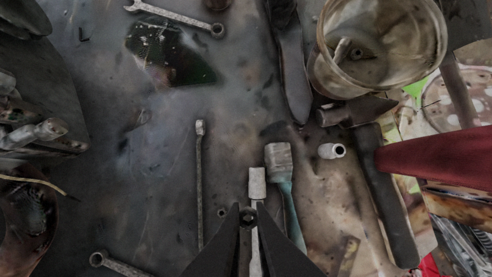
What is the projected distance from the fingertips to the silver socket extension at (259, 178) along the approach direction, in inches?
=> Projected onto the approach axis, the distance from the fingertips to the silver socket extension at (259, 178) comes to 3.6 inches.
Which way must you shift to be aligned with the silver socket extension at (259, 178): left or right?
=> To bring the tool in line with the silver socket extension at (259, 178), nudge it right.
how far is the hand from the teal handled paint brush at (272, 161) at the finger tips
(Unit: inches)
=> Distance from the fingertips to the teal handled paint brush at (272, 161): 4.7 inches.
Where's the silver wrench at (156, 11) relative to the claw, left or right?
=> The silver wrench at (156, 11) is positioned to the gripper's left.
Before approaching the long thin spanner, how far must I move horizontally and vertically to be lined up, in inches?
=> The in-plane displacement between the gripper axis and the long thin spanner amounts to 2.2 inches to the left and 0.4 inches up.
Looking at this wrist-camera photo, should the end effector go up or down to be pointed right at the dark grey bar at (399, 236)?
=> To face the dark grey bar at (399, 236) head-on, the arm should shift in its camera frame down.
My fingers vs the dark grey bar at (399, 236): how far apart, left to right, in inches?
=> Laterally, the dark grey bar at (399, 236) lies away from the gripper tips by 7.5 inches to the right.
